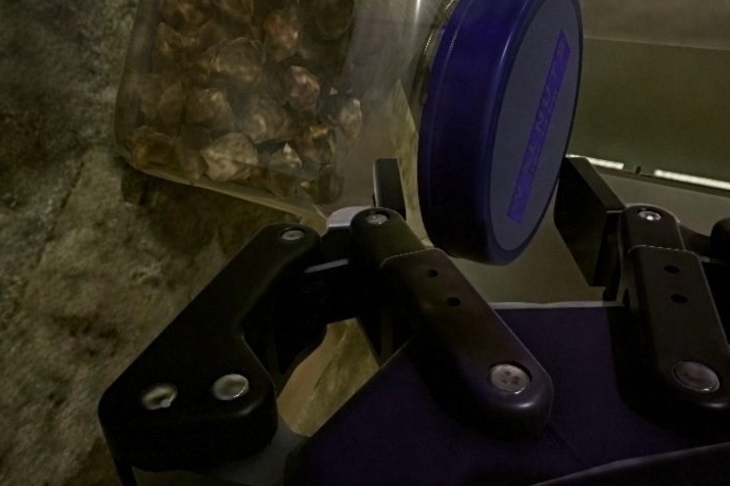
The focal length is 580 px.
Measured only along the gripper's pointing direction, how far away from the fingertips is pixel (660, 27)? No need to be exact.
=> About 15 cm.
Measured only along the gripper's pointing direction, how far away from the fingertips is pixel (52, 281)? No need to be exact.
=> About 6 cm.
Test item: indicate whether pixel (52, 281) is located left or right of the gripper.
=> Left.
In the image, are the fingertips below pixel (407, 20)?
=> Yes.
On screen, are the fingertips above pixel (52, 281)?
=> Yes.
